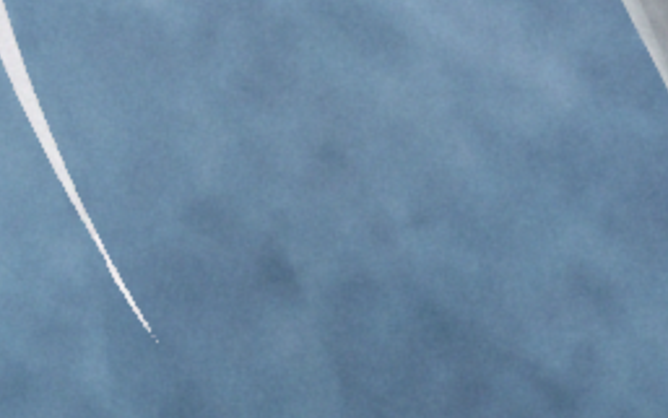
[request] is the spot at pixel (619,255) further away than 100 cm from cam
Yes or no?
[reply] no
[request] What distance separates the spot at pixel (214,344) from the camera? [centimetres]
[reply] 64.0 cm
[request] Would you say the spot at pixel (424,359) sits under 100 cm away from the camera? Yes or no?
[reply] yes
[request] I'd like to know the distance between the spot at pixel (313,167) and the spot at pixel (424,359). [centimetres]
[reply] 2.3 cm
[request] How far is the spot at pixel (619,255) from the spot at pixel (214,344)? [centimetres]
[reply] 4.2 cm
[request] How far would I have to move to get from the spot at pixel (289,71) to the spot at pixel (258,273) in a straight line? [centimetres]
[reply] 2.2 cm
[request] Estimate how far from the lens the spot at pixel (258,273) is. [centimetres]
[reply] 64.4 cm
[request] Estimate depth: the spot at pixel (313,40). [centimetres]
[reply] 65.4 cm
